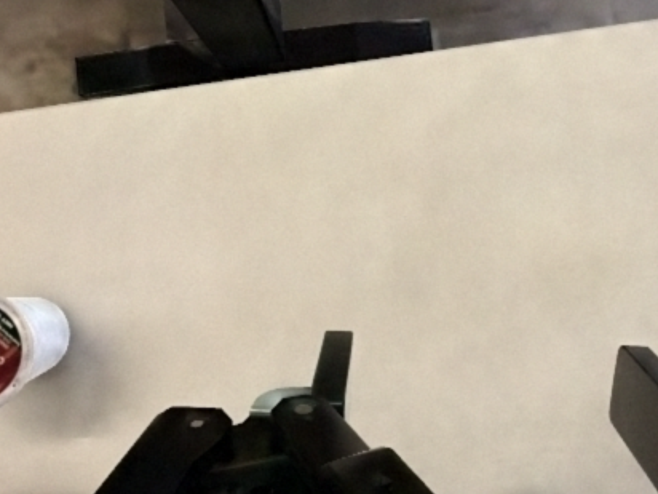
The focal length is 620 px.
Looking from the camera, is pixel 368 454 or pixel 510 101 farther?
pixel 510 101

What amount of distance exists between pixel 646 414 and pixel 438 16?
1118mm

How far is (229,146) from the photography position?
0.296 meters

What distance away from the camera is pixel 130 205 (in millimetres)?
299

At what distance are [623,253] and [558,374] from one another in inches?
2.56

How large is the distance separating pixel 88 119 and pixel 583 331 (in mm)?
257

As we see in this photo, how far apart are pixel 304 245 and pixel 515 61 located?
13.4cm

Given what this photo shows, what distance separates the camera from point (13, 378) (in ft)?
0.844

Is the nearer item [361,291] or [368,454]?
[368,454]

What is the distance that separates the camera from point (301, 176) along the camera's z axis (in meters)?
0.294

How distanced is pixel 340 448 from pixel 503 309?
8.00 inches

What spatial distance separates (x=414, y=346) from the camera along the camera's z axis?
0.293 m

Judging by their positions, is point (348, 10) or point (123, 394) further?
point (348, 10)

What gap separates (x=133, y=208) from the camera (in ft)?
0.981

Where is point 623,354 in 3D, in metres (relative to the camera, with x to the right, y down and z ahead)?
(0.073, 0.026, 0.151)

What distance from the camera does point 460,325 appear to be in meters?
0.291

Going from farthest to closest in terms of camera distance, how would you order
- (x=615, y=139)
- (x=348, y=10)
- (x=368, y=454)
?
(x=348, y=10)
(x=615, y=139)
(x=368, y=454)

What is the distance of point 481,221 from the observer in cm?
29.0

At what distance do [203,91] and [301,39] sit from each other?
794 millimetres

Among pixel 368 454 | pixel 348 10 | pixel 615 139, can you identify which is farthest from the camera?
pixel 348 10

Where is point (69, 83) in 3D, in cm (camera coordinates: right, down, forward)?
(-49.3, -31.2, 118.3)

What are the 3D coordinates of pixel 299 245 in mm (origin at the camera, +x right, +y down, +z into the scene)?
(-14, -1, 295)

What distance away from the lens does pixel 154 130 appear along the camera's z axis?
29.8 centimetres
